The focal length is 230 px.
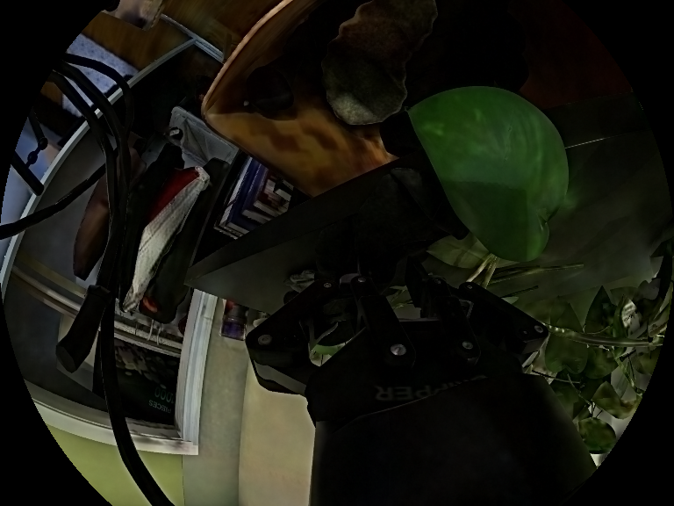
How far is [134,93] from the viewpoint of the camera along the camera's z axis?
0.915 metres

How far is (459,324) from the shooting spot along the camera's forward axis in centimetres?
7.9

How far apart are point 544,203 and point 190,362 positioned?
950 millimetres

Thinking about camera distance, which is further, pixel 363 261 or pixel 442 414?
pixel 363 261

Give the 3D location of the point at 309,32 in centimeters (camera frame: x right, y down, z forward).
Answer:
(-3.3, -26.2, 18.8)

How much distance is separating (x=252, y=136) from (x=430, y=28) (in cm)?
20.8

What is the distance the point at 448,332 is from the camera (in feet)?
0.248

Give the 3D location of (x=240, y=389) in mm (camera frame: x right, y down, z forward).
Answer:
(-394, 560, 786)

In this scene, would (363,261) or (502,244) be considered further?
(363,261)

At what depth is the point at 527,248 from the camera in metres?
0.083

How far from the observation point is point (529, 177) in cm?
8.0

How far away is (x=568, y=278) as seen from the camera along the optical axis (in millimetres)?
216

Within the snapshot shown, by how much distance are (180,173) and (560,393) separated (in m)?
1.353

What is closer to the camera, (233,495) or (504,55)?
(504,55)

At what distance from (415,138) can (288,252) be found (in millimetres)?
258

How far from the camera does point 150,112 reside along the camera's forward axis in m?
1.034

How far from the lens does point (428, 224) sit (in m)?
0.142
